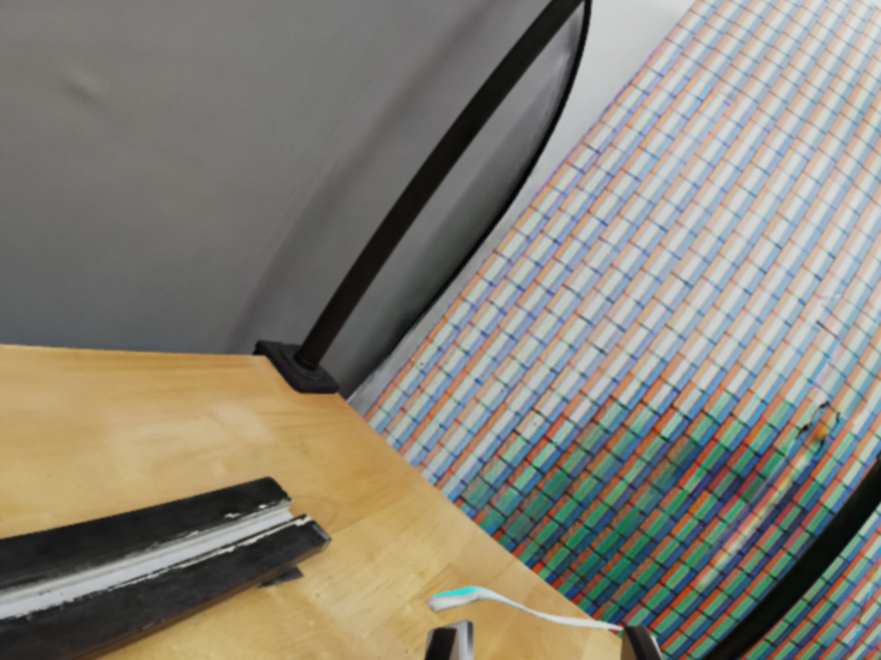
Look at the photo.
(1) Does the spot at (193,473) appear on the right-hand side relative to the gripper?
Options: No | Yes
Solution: No
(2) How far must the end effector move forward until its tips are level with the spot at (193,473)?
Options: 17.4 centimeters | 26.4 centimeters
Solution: 17.4 centimeters
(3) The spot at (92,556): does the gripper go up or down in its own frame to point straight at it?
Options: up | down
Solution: down
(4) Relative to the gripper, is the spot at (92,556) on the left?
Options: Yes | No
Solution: Yes
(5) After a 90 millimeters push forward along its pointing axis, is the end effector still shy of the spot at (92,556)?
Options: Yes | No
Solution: No
